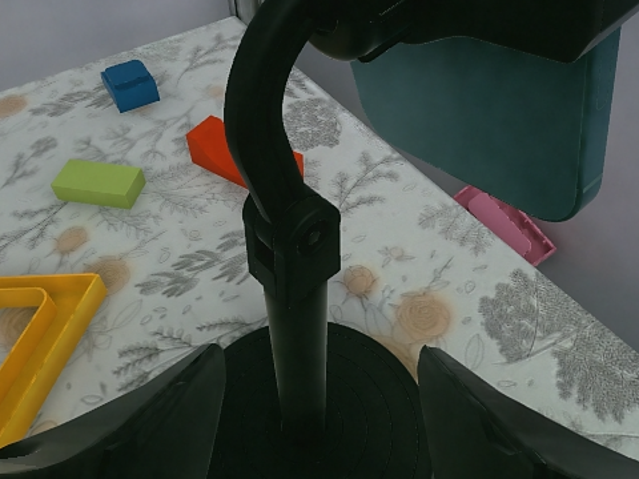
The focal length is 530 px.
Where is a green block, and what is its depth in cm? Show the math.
Location: (123, 181)
Endpoints: (56, 177), (142, 189)
Apparent span = sqrt((142 - 56)^2 + (189 - 177)^2) = 87 px
True span ≈ 5.3 cm
Depth = focal length * true span / apparent span = 530 * 5.3 / 87 = 32.3 cm
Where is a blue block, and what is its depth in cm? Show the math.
Location: (139, 83)
Endpoints: (122, 62), (137, 107)
Apparent span = sqrt((137 - 122)^2 + (107 - 62)^2) = 47 px
True span ≈ 3.7 cm
Depth = focal length * true span / apparent span = 530 * 3.7 / 47 = 41.7 cm
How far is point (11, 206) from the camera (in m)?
0.336
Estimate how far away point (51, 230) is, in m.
0.321
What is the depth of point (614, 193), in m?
0.266
